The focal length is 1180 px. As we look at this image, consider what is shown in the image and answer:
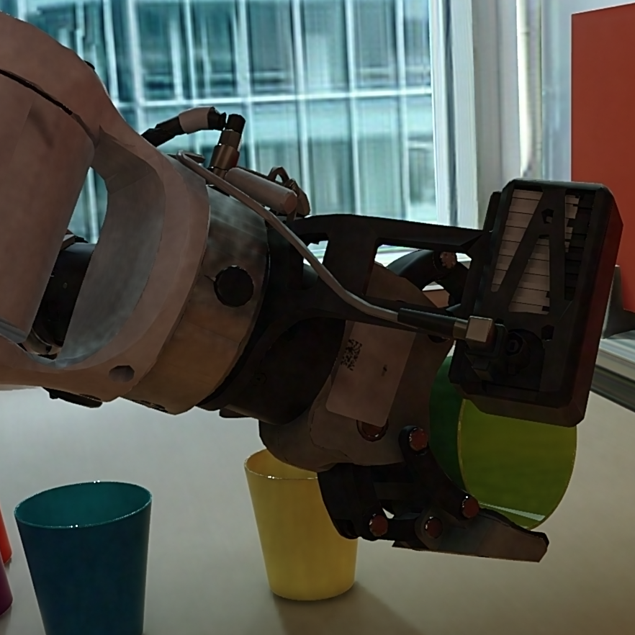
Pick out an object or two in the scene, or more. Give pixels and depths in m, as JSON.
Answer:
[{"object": "blue plastic cup", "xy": [91, 589], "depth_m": 0.636}]

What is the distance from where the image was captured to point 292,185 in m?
0.429

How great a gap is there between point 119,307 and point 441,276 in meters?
0.129

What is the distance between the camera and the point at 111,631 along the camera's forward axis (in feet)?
2.125

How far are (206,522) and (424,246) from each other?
1.759 ft

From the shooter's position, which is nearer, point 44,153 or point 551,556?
point 44,153

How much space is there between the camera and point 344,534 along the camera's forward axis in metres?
0.426

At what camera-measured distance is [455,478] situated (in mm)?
439

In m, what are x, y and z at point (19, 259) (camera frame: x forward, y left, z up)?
(0.337, 0.084, 0.016)

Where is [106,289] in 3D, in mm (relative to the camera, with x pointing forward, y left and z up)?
(391, 69, 9)

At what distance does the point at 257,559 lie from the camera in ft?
2.554

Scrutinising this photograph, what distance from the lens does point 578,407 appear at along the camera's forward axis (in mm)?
328

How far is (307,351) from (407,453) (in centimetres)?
5.4

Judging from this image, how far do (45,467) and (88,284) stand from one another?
62.9cm

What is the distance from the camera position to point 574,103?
1.251 meters

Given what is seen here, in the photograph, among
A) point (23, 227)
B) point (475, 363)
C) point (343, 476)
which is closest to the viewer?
point (475, 363)

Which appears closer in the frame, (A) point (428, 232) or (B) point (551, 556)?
(A) point (428, 232)

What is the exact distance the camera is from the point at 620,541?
0.775 metres
